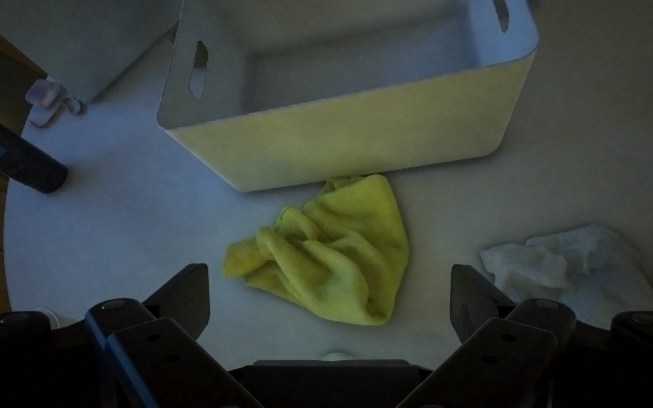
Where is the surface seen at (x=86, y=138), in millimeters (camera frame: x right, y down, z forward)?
(-431, -118, 684)

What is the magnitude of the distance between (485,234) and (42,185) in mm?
671

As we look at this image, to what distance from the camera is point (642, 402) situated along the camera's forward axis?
7.8cm

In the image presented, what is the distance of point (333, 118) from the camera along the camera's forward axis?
38.1 cm

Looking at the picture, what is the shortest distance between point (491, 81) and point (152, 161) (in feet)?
1.66

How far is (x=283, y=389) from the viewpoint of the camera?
0.06m

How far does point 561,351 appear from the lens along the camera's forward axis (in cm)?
7.3

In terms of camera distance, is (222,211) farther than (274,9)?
No

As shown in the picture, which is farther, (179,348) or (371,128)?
(371,128)

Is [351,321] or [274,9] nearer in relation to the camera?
[351,321]

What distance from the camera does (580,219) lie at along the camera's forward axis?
1.315 feet

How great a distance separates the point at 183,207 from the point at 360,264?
11.17 inches

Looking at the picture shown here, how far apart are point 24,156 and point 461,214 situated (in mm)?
638

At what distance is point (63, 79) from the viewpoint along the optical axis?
665mm

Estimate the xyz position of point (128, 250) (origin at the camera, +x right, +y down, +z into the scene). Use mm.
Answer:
(-283, 66, 544)

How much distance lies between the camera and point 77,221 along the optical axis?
596 millimetres

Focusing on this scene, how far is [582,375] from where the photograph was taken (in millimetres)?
82
